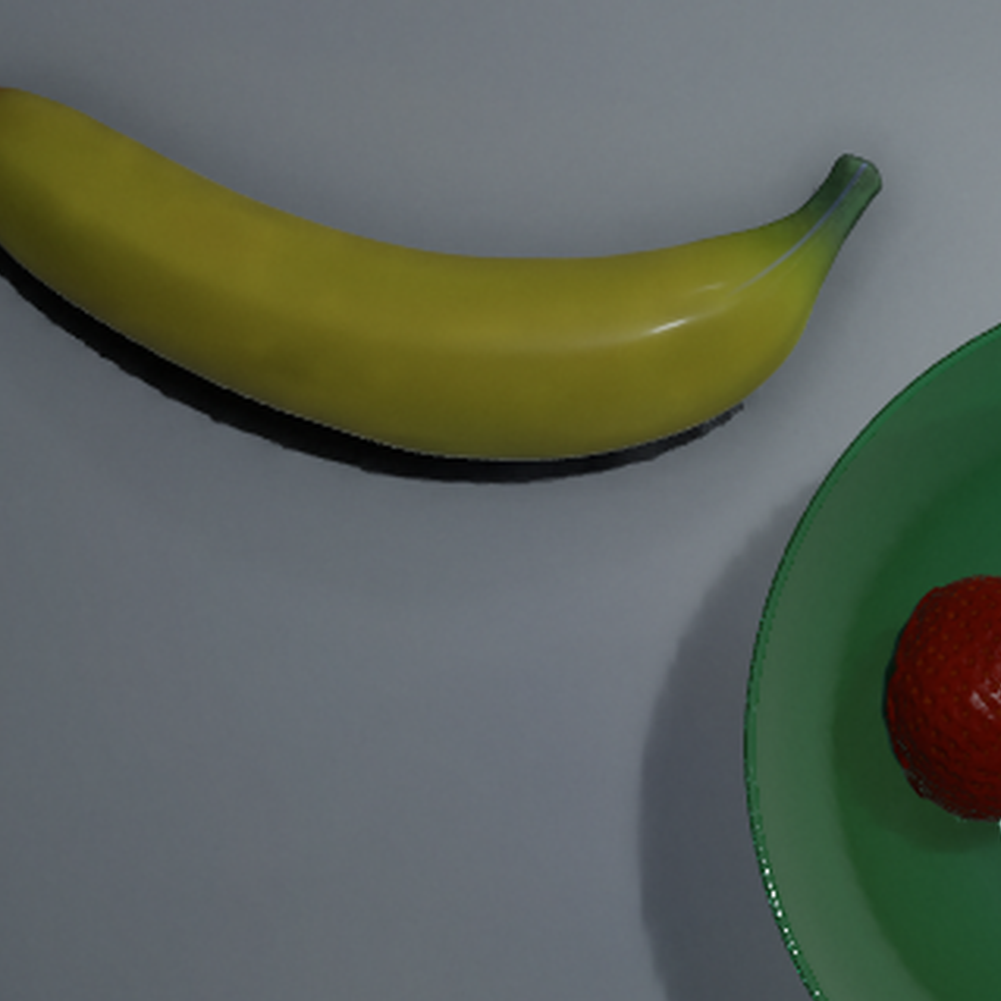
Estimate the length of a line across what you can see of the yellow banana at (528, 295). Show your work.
True size: about 15.2 cm
Edges: (13, 254), (809, 318)
Apparent size = sqrt((809 - 13)^2 + (318 - 254)^2) = 799 px
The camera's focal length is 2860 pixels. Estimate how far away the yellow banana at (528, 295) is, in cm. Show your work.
Depth = focal length * true size / apparent size = 2860 * 15.2 / 799 = 54.4 cm
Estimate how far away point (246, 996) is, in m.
0.541
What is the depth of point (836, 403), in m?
0.551
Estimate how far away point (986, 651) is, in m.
0.494
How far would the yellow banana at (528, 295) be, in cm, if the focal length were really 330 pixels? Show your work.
Depth = focal length * true size / apparent size = 330 * 15.2 / 799 = 6.3 cm
